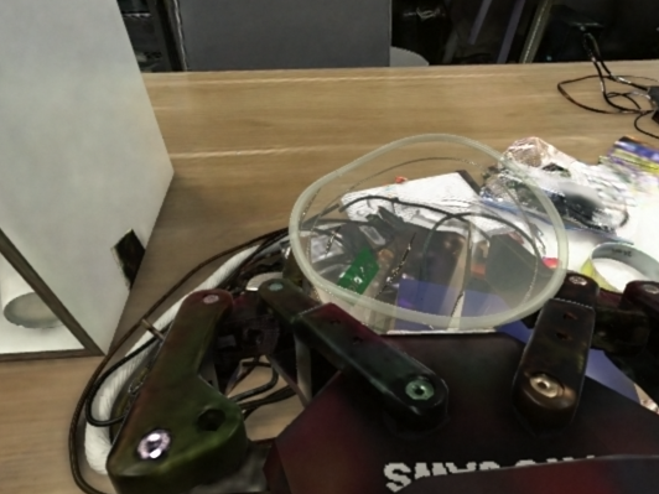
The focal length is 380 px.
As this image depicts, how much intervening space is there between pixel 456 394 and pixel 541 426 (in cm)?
1.6

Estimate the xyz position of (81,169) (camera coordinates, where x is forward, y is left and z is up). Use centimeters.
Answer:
(33.6, 21.5, 6.8)

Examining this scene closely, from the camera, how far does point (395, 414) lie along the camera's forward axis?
74 millimetres

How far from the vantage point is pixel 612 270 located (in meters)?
0.443

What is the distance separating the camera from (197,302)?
4.38 inches

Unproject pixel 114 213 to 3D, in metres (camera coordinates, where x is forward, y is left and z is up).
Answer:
(0.391, 0.217, 0.034)

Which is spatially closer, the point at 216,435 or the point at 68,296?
the point at 216,435

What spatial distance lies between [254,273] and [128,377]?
0.152 meters

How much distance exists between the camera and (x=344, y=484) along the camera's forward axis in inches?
2.56

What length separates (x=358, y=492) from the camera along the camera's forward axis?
6.4cm

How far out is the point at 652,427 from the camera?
74 millimetres

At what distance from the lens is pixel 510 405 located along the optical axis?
0.078 meters

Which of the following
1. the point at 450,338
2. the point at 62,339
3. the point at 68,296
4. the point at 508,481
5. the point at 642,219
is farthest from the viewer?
the point at 642,219

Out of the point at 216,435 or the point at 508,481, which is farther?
the point at 216,435

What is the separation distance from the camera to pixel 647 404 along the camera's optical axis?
0.333 metres

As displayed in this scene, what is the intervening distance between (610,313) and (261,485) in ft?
0.353

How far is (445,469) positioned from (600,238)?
0.529 m
